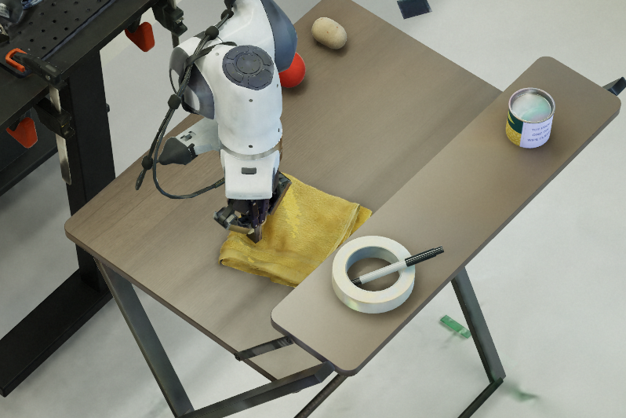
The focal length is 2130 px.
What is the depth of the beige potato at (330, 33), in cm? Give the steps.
Actual size ≈ 5.9 cm
Endpoints: (313, 24), (345, 41)
Apparent size = √((345 − 313)² + (41 − 24)²) = 36 px
Depth = focal length × actual size / apparent size = 2130 × 5.9 / 36 = 349.1 cm
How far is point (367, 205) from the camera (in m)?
3.134
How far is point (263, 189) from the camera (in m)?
2.870
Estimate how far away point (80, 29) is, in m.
3.252
